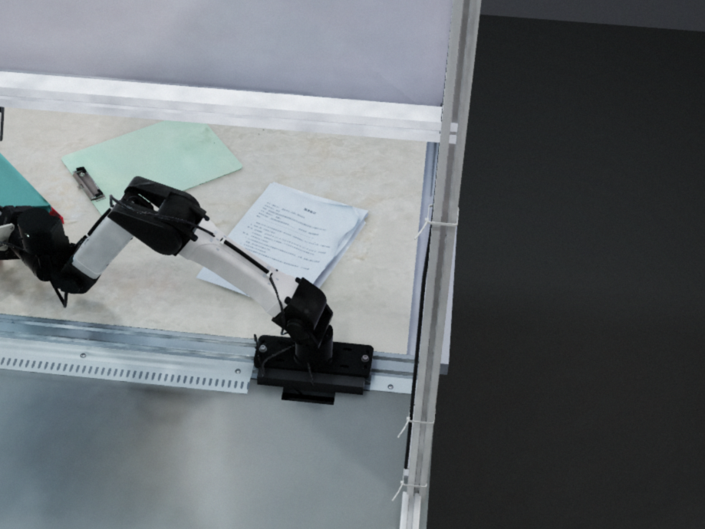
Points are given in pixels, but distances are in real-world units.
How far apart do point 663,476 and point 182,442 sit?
1387 millimetres

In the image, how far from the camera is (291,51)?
2685 mm

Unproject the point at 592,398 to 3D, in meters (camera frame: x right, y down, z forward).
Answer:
(0.601, 0.335, 3.138)

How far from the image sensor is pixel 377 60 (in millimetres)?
2678

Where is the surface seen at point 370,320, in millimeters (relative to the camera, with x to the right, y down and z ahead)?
(33, 101, 2266)

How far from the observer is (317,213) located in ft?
8.062

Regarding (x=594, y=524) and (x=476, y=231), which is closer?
(x=594, y=524)

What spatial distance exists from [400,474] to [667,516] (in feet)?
3.639

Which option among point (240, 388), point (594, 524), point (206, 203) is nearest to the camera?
point (240, 388)

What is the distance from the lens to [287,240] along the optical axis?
7.864 feet

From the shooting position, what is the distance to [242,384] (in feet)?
7.043

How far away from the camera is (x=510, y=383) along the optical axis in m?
3.162

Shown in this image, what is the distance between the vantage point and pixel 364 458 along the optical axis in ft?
6.720

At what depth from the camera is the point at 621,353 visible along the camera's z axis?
324.7cm

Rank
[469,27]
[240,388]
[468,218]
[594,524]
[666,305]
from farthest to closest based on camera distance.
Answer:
[468,218]
[666,305]
[594,524]
[240,388]
[469,27]

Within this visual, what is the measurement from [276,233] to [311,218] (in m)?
0.083

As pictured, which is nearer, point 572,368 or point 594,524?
point 594,524

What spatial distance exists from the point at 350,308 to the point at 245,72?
713mm

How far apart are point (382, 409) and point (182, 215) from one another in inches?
18.55

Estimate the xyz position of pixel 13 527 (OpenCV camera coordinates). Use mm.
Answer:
(-524, 407, 1931)

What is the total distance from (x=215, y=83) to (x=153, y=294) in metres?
0.660

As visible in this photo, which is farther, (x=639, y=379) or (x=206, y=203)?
(x=639, y=379)

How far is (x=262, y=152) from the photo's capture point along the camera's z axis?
259.0 cm
